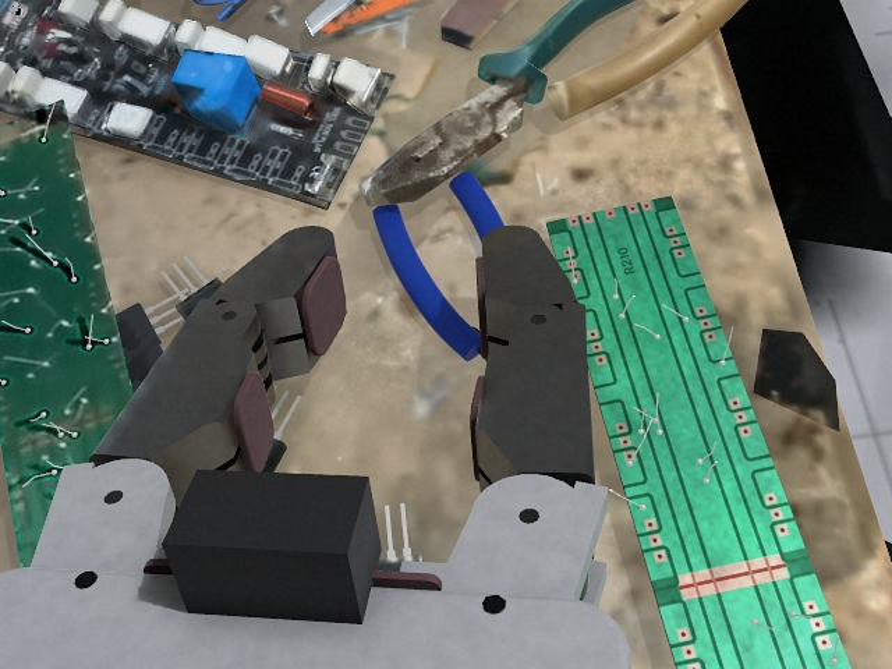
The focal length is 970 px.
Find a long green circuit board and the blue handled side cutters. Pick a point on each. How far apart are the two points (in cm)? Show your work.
Long green circuit board: at (679, 421), depth ~ 33.5 cm
Blue handled side cutters: at (428, 290), depth ~ 37.4 cm
Gap in the image plane ~ 9.9 cm
Depth gap = 37.4 - 33.5 = 3.9 cm
Distance = sqrt(gap in the image plane**2 + depth gap**2) = sqrt(9.9**2 + 3.9**2) = 10.6 cm
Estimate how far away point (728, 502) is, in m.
0.32
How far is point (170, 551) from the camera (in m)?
0.20
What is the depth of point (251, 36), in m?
0.45
